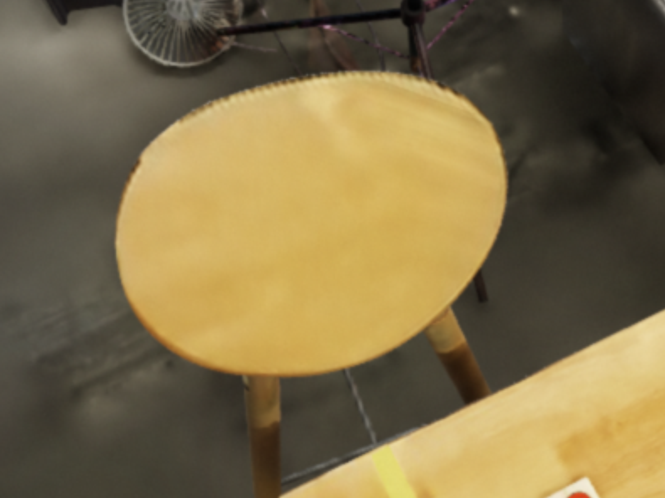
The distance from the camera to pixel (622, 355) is 1.3 m.
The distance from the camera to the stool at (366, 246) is 1.4 m.
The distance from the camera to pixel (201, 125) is 1.4 m.
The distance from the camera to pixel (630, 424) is 1.3 m.
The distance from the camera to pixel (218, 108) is 1.4 m.
